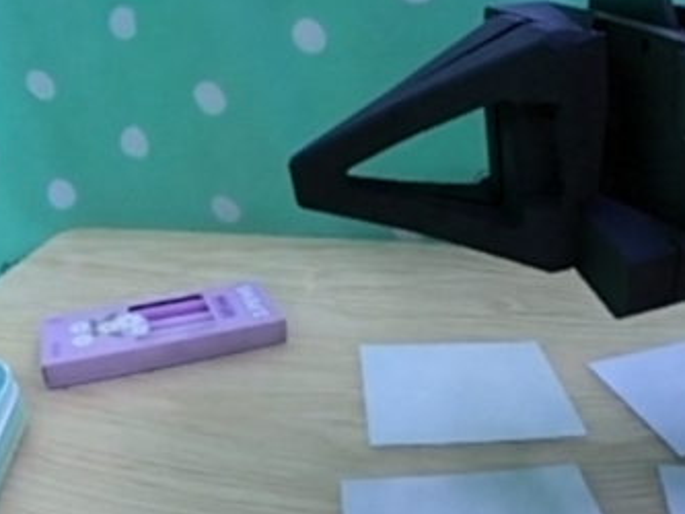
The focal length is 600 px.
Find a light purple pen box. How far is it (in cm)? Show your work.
Position in the image: (249, 319)
Endpoints: (41, 355), (279, 310)
Apparent size = √((279 - 41)² + (355 - 310)²) = 242 px
Real size ≈ 14.1 cm
Depth = focal length · real size / apparent size = 600 · 14.1 / 242 = 35.0 cm
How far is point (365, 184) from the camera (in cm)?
16.6
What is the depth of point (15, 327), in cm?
36.9
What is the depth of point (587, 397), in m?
0.302
